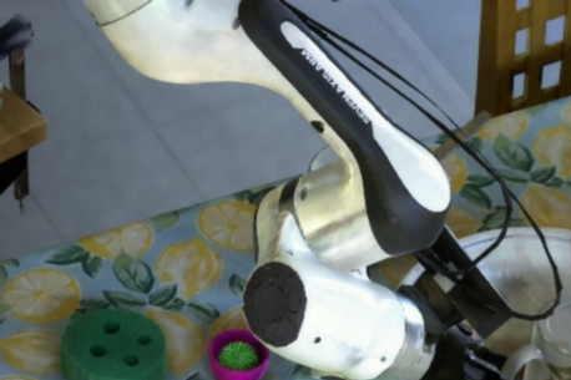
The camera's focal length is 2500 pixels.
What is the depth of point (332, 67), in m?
2.111
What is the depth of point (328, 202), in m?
2.136
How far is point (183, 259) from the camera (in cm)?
253.3
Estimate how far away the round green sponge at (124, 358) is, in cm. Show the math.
Real size ≈ 10.3 cm
Edges: (60, 350), (168, 364)
Apparent size = √((168 − 60)² + (364 − 350)²) = 109 px
Depth = focal length × real size ÷ apparent size = 2500 × 10.3 ÷ 109 = 236.2 cm
